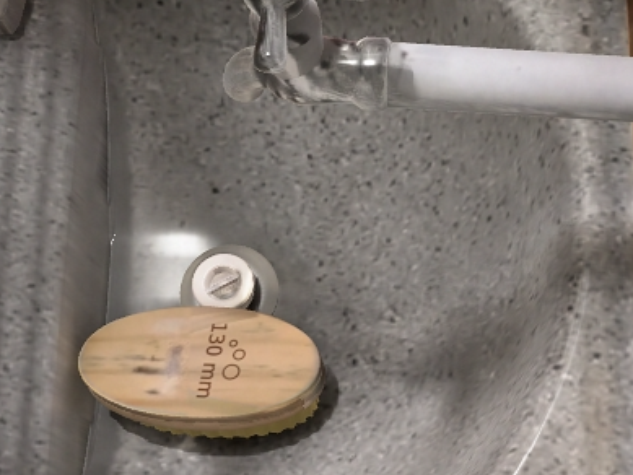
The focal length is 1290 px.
Query: What is the distance between the white sink plug @ (x=222, y=272) and the wooden scrub brush @ (x=259, y=368), measured point to point (inches)?
Result: The white sink plug @ (x=222, y=272) and the wooden scrub brush @ (x=259, y=368) are 3.2 inches apart.
Query: What is the distance between the white pipe @ (x=420, y=75) and the surface at (x=135, y=150), measured point to point (inches)?
Result: The white pipe @ (x=420, y=75) and the surface at (x=135, y=150) are 14.1 inches apart.
Query: What is the distance between the surface at (x=401, y=303) and the surface at (x=340, y=454), measured point to point (inches)?
Result: The surface at (x=401, y=303) and the surface at (x=340, y=454) are 3.6 inches apart.
Query: What is the distance between the surface at (x=303, y=132) and the surface at (x=376, y=277), measured point to point (inches)?
Result: The surface at (x=303, y=132) and the surface at (x=376, y=277) are 3.9 inches apart.
Query: What is the distance between the surface at (x=191, y=459) and the surface at (x=56, y=117), measured point to point (inches)?
Result: The surface at (x=191, y=459) and the surface at (x=56, y=117) are 8.0 inches apart.
Query: Which is closer: the wooden scrub brush @ (x=259, y=368), the white pipe @ (x=420, y=75)?
Result: Of the white pipe @ (x=420, y=75) and the wooden scrub brush @ (x=259, y=368), the one nearer the lens is the white pipe.
